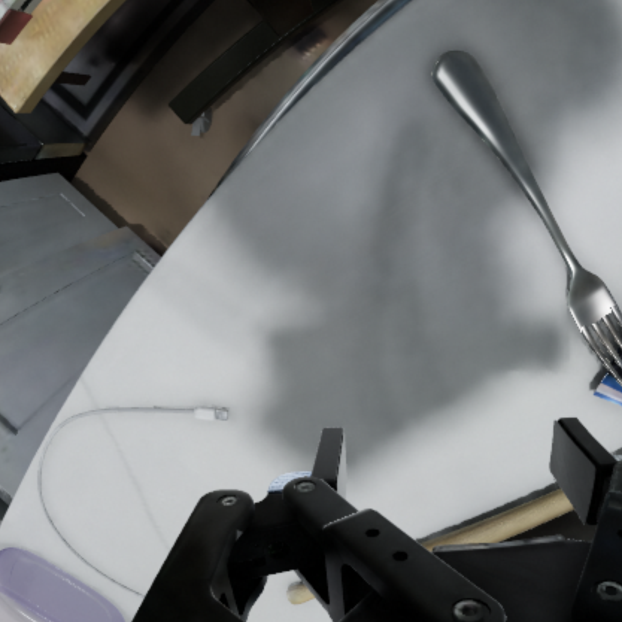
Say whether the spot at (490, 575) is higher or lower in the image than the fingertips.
Lower.
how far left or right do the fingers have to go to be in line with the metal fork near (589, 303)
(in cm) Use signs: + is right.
8.7
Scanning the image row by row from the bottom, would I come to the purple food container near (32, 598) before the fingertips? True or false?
True.
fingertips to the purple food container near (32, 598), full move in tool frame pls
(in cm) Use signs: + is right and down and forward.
-29.5, 18.5, 5.6
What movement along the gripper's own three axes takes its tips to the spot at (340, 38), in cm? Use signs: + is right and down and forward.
-4.8, -20.1, 15.1
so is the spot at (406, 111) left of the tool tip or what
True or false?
True.
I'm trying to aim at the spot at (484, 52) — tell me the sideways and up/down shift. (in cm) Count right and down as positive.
2.3, -15.9
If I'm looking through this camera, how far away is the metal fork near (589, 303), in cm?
22.5
